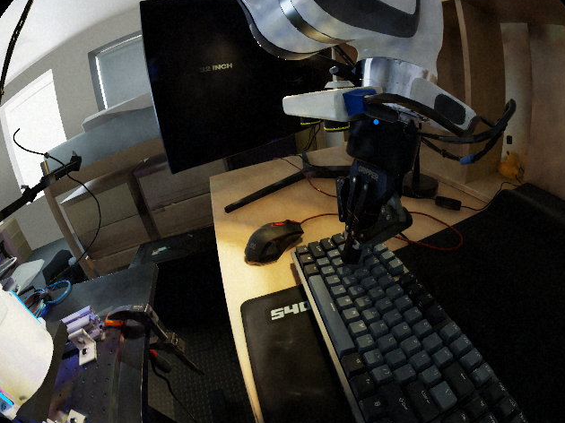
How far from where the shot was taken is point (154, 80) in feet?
1.359

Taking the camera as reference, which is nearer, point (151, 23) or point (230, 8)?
point (151, 23)

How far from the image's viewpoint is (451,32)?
19.34 inches

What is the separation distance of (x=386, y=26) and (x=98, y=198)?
191.2 centimetres

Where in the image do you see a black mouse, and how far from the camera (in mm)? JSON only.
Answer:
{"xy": [273, 248], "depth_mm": 382}

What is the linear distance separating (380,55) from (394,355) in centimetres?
27.1

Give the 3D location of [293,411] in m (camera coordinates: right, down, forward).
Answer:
(0.009, 0.184, 0.168)

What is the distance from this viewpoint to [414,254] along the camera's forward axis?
12.94 inches

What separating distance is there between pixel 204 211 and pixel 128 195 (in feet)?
1.939

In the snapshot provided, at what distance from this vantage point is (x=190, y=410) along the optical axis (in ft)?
2.389

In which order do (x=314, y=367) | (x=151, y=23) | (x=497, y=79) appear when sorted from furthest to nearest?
1. (x=497, y=79)
2. (x=151, y=23)
3. (x=314, y=367)

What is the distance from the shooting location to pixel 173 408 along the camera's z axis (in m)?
0.730

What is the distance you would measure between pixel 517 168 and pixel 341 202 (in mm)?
622

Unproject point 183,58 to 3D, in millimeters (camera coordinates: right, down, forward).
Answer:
(-208, -321, 407)

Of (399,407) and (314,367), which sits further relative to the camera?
(314,367)

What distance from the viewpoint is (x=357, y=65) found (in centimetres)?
20.4

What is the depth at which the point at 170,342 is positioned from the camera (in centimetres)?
33.7

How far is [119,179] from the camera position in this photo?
142.5cm
